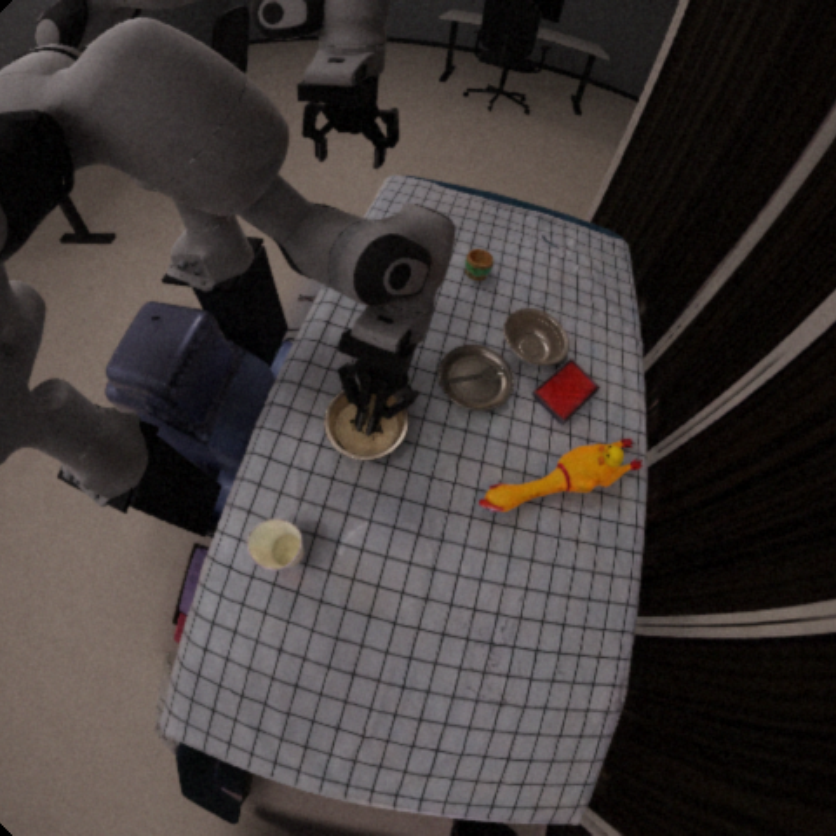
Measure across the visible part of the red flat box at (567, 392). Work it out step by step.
True size ≈ 8.6 cm
Edges: (550, 375), (582, 407)
Apparent size = √((582 − 550)² + (407 − 375)²) = 45 px
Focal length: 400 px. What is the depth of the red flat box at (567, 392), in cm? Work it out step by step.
Depth = focal length × true size ÷ apparent size = 400 × 8.6 ÷ 45 = 76.4 cm
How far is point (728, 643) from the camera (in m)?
0.544
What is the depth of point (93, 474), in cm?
49.7
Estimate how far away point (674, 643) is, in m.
0.704
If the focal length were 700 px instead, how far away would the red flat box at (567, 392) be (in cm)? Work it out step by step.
Depth = focal length × true size ÷ apparent size = 700 × 8.6 ÷ 45 = 133.8 cm
